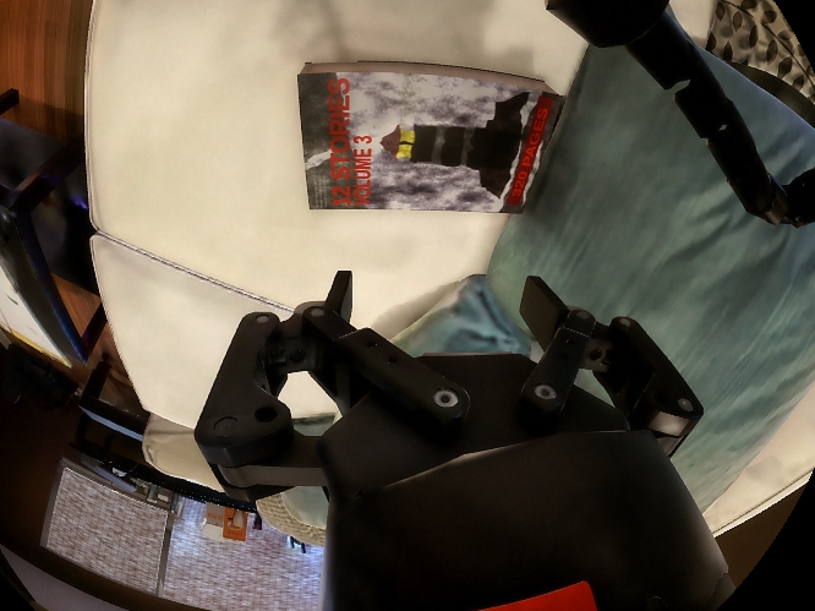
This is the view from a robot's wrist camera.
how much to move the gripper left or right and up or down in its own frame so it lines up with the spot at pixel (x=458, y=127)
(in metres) Right 0.020 m and up 0.078 m.
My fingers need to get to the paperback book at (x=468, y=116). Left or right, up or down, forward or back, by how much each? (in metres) Right 0.025 m, up 0.086 m and forward 0.064 m.
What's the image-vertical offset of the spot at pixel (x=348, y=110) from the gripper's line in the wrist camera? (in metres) Up 0.088 m.
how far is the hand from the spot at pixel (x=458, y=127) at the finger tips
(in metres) 0.105 m.
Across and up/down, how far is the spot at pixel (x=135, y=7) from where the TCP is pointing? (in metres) Left 0.213 m and up 0.194 m.
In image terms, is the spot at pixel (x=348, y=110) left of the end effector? Yes.
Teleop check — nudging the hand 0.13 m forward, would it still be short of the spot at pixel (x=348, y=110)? No.
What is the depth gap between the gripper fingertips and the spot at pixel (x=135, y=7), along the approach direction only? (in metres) 0.049 m.
